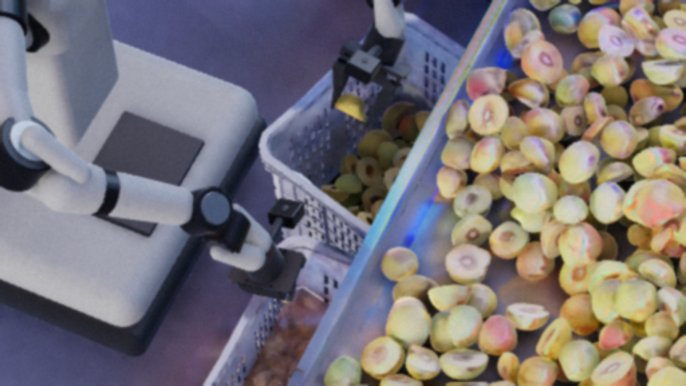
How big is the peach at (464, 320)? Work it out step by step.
Actual size: about 6.1 cm
Edge pixels: (464, 305), (464, 348)
Size in the image = 348 - 305 = 43 px
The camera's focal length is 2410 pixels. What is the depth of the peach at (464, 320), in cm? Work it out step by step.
Depth = focal length * actual size / size in the image = 2410 * 6.1 / 43 = 341.9 cm
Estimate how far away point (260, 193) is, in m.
4.11
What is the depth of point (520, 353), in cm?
348.6
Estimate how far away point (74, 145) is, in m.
3.76
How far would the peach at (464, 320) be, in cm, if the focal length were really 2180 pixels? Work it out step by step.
Depth = focal length * actual size / size in the image = 2180 * 6.1 / 43 = 309.3 cm
